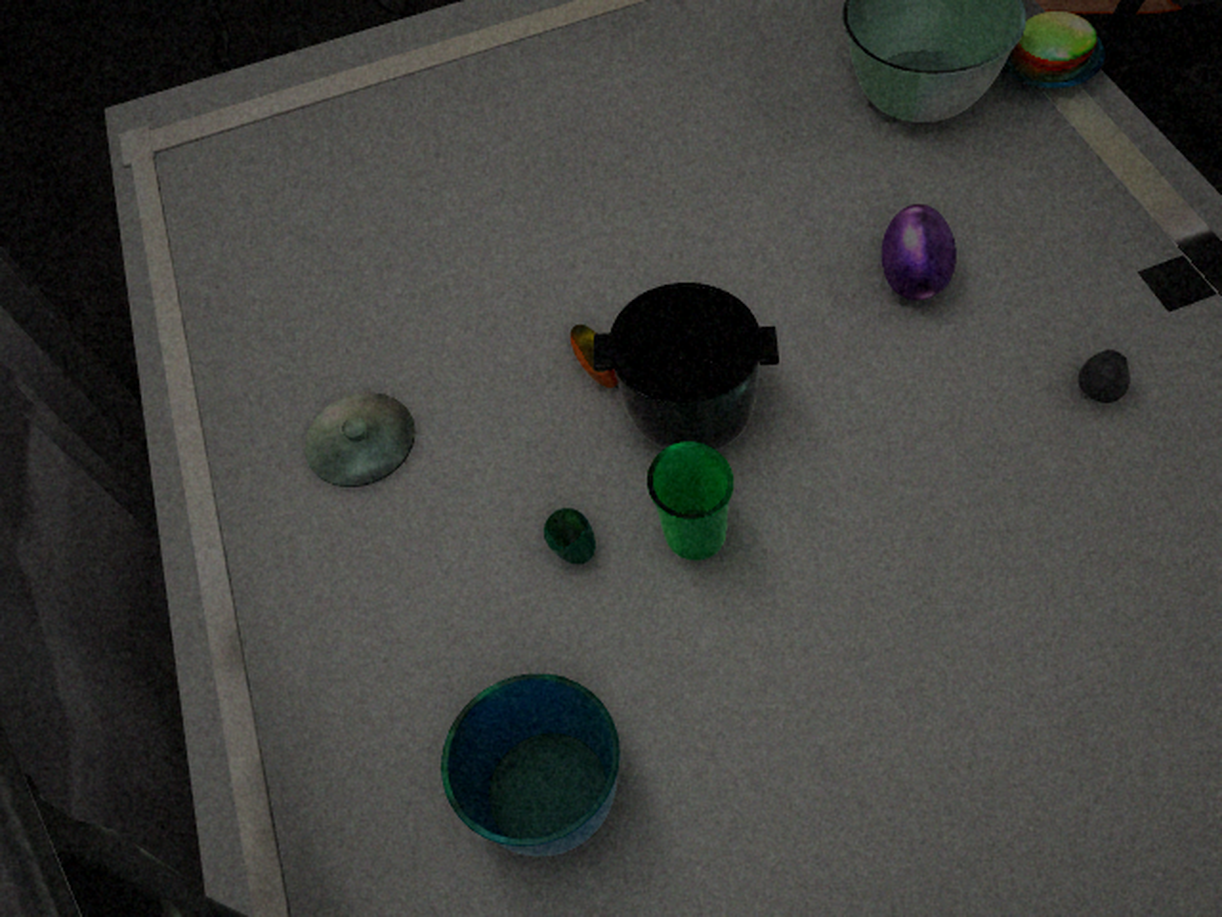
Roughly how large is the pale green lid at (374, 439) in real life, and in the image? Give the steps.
Real size ≈ 9.1 cm
Opposite edges: (305, 439), (414, 439)
Apparent size = 414 - 305 = 109 px
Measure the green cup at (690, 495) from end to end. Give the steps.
Real size ≈ 9.0 cm
Opposite edges: (690, 441), (690, 559)
Apparent size = 559 - 441 = 118 px
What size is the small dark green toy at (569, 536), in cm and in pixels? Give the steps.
Real size ≈ 4.1 cm
Opposite edges: (569, 508), (569, 563)
Apparent size = 563 - 508 = 55 px
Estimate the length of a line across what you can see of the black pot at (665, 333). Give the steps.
Real size ≈ 13.0 cm
Opposite edges: (632, 300), (748, 423)
Apparent size = √((748 - 632)² + (423 - 300)²) = 169 px
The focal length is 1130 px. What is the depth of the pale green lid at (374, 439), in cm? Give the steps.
Distance from the camera = focal length × real size / apparent size = 1130 × 9.1 / 109 = 94.3 cm
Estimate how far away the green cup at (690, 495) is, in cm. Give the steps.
Distance from the camera = focal length × real size / apparent size = 1130 × 9.0 / 118 = 86.2 cm
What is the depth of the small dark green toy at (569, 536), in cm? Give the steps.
Distance from the camera = focal length × real size / apparent size = 1130 × 4.1 / 55 = 84.2 cm
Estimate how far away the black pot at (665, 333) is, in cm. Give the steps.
Distance from the camera = focal length × real size / apparent size = 1130 × 13.0 / 169 = 86.9 cm
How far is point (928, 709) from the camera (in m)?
0.760
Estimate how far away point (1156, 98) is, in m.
2.135
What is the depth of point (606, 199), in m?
1.041
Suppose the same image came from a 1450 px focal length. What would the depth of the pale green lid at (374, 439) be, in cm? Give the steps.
Distance from the camera = focal length × real size / apparent size = 1450 × 9.1 / 109 = 121.1 cm
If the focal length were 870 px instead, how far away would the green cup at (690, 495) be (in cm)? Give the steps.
Distance from the camera = focal length × real size / apparent size = 870 × 9.0 / 118 = 66.4 cm
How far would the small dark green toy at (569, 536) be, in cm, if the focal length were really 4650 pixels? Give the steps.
Distance from the camera = focal length × real size / apparent size = 4650 × 4.1 / 55 = 346.6 cm
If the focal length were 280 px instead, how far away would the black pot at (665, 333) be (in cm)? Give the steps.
Distance from the camera = focal length × real size / apparent size = 280 × 13.0 / 169 = 21.5 cm
